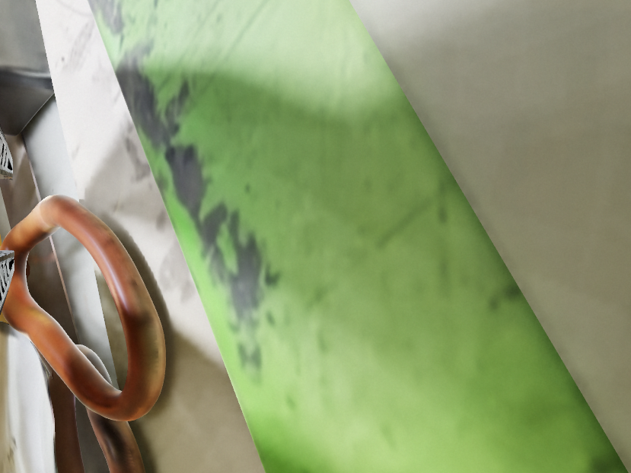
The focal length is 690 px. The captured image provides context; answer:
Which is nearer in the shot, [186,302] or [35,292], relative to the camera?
[186,302]

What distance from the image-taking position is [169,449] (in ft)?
0.58

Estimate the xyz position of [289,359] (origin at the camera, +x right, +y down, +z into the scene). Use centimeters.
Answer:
(-0.5, 2.1, 12.1)

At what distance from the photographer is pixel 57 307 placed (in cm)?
24.6

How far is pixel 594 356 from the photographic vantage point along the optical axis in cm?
7.4

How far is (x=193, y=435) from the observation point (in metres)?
0.17

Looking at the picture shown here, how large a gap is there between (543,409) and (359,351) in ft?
0.10

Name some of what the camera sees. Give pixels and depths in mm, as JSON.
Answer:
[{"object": "brown handled scissors", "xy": [74, 363], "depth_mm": 191}]

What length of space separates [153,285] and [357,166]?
9.1 centimetres

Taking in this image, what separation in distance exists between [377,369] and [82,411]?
0.16m

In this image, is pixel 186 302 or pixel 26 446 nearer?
pixel 186 302

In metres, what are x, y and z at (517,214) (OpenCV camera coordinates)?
(0.023, -0.003, 0.080)

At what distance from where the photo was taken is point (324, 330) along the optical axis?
0.375 ft

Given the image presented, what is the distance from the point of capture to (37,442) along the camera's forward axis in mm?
200

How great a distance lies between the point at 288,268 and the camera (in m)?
0.12

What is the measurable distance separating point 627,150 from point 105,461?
20.1cm

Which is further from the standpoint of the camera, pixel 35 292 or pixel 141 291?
pixel 35 292

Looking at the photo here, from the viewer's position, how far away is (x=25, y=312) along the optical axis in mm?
209
